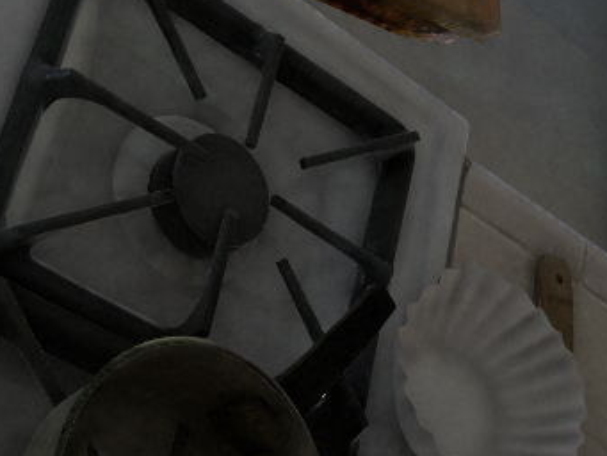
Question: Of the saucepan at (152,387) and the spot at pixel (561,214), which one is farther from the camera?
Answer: The spot at pixel (561,214).

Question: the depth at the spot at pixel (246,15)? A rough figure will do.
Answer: Around 91cm.

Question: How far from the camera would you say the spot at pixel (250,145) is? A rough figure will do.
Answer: Around 84cm.

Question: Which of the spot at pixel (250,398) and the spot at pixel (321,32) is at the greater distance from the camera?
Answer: The spot at pixel (321,32).

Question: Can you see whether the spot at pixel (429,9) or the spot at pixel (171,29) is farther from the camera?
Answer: The spot at pixel (429,9).

